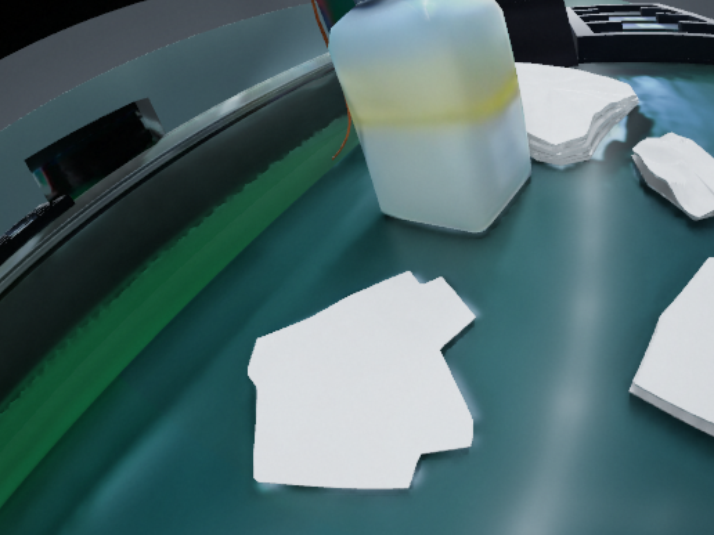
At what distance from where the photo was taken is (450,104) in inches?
4.01

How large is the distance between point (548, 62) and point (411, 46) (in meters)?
0.273

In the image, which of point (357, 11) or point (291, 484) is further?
point (357, 11)

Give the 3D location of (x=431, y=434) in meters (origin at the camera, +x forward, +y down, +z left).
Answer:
(0.075, 0.035, -0.016)

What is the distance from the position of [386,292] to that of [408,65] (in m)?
0.070

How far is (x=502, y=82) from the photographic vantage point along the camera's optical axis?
11.5cm

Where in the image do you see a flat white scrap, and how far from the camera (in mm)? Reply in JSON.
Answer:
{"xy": [321, 423], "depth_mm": 85}

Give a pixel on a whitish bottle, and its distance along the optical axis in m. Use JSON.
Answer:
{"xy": [461, 158], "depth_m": 0.111}

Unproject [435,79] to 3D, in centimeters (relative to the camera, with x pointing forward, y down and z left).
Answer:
(9.9, -5.4, -2.4)

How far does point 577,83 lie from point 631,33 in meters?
0.161

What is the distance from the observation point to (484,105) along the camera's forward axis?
109mm

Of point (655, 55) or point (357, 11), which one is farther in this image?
point (655, 55)

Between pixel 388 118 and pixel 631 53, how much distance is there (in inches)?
12.08

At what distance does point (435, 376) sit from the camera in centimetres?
8.6

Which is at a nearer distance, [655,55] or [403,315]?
[403,315]

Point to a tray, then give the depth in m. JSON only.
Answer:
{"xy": [644, 47], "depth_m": 0.235}

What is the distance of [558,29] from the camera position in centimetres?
25.6

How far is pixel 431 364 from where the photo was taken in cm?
9.0

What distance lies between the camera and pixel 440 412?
0.257 feet

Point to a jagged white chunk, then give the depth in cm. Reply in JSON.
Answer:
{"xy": [666, 167], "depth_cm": 10.4}

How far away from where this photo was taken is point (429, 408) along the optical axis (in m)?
0.080
